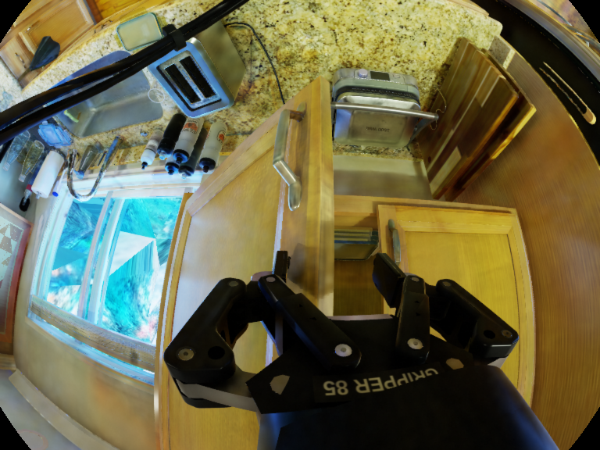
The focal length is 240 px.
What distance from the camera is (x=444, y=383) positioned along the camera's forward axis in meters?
0.031

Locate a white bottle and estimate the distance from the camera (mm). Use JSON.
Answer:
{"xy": [191, 133], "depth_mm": 822}

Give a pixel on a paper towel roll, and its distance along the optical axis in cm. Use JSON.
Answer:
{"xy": [49, 162], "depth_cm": 89.6}

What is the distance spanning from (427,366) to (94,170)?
160.4 cm

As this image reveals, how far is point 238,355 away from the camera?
0.652 ft

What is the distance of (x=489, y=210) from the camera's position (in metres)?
0.502

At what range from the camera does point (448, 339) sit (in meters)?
0.101

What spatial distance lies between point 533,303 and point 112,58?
1.858 m

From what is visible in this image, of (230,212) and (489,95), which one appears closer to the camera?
(230,212)

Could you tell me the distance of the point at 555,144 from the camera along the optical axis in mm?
324

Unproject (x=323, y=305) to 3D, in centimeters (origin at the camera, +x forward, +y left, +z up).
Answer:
(14.3, -1.4, -5.0)

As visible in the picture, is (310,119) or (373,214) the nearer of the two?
(310,119)

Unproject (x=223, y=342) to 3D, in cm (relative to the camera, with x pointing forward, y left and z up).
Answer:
(7.1, 2.6, -3.9)

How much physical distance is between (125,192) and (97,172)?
0.273 meters

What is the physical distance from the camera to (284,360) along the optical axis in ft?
0.234

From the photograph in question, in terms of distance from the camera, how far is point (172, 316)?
15.24 inches

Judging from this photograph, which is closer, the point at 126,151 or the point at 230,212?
the point at 230,212

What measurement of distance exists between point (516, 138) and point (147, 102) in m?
1.534

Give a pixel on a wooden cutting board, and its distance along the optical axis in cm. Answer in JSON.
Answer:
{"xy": [449, 145], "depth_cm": 65.2}

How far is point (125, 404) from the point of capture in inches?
22.39
